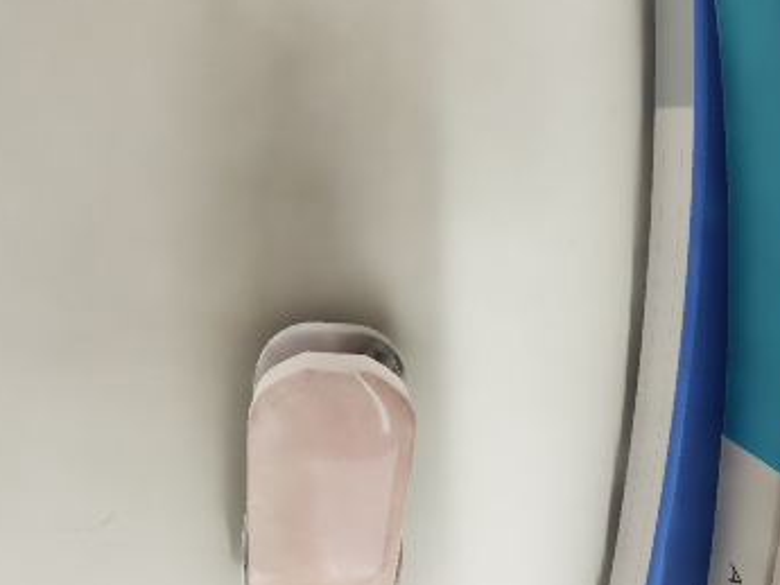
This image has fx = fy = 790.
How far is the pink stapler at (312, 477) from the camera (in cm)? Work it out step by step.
Real span: about 2.3 cm
Opposite edges: (248, 473), (408, 483)
Span in the image = sqrt((408 - 248)^2 + (483 - 473)^2) = 160 px
Depth = focal length * real span / span in the image = 790 * 2.3 / 160 = 11.4 cm
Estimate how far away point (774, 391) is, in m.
0.11
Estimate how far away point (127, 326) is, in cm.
14.0
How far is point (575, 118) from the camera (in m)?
0.14
